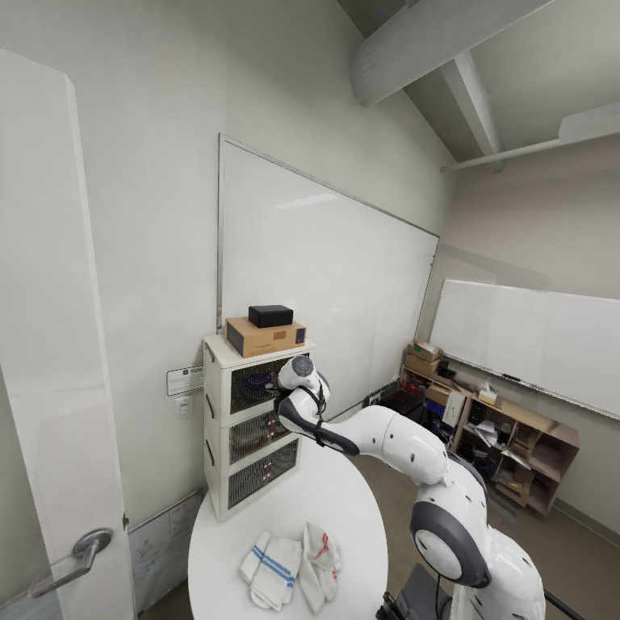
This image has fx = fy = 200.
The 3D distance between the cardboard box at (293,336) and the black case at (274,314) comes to 13.4 cm.
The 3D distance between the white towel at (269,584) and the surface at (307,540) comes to 18.6 cm.
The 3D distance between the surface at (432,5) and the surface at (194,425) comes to 216.6 cm.
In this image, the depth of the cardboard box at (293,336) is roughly 94.9 cm.
